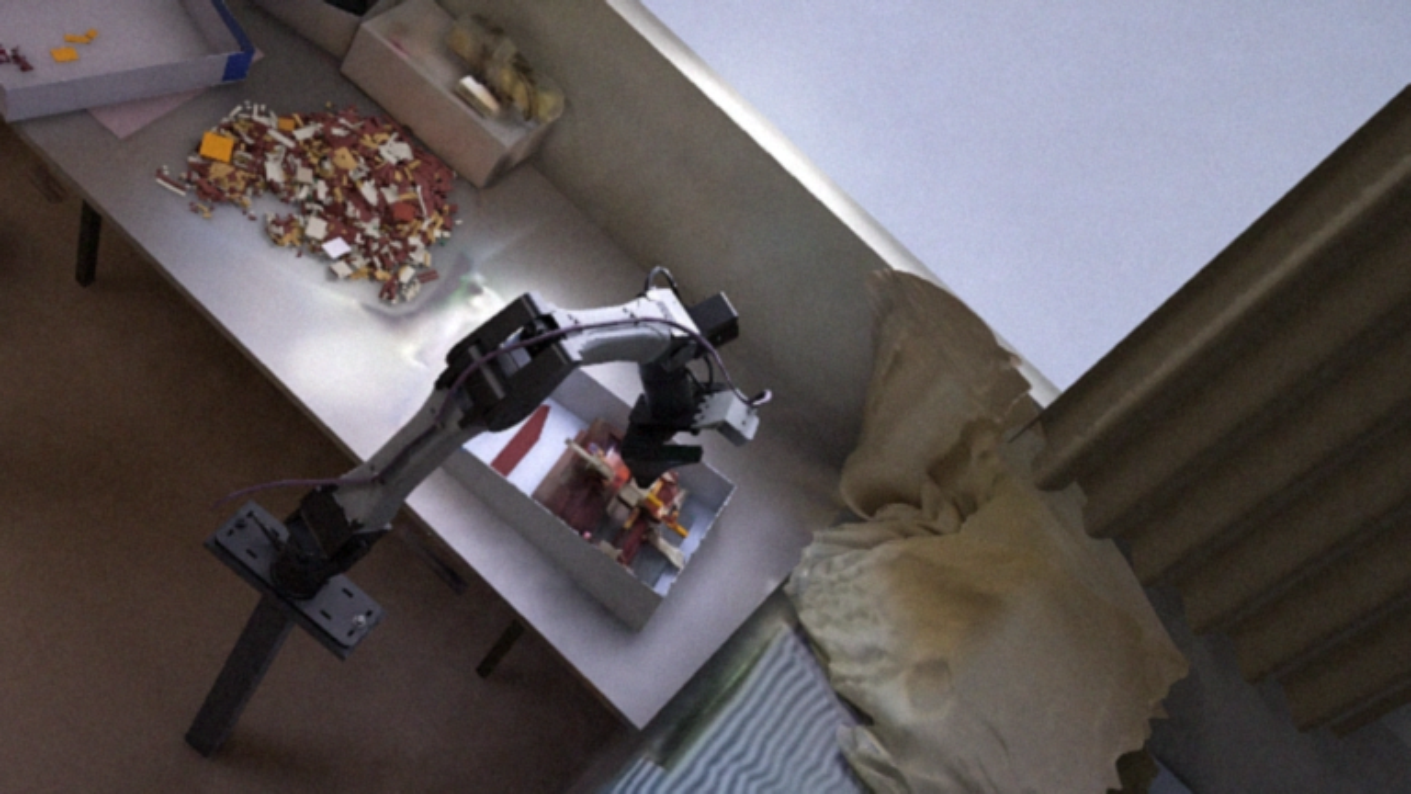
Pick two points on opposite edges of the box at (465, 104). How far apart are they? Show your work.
Real size ≈ 30.0 cm
Edges: (367, 21), (527, 156)
Size in the image = √((527 − 367)² + (156 − 21)²) = 209 px
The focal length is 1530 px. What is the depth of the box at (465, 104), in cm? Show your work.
Distance = focal length × real size / size in the image = 1530 × 30.0 / 209 = 219.6 cm
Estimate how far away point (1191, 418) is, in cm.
195.1
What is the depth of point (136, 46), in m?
2.118
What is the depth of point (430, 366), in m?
2.050
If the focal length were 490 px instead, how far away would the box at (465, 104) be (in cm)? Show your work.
Distance = focal length × real size / size in the image = 490 × 30.0 / 209 = 70.3 cm
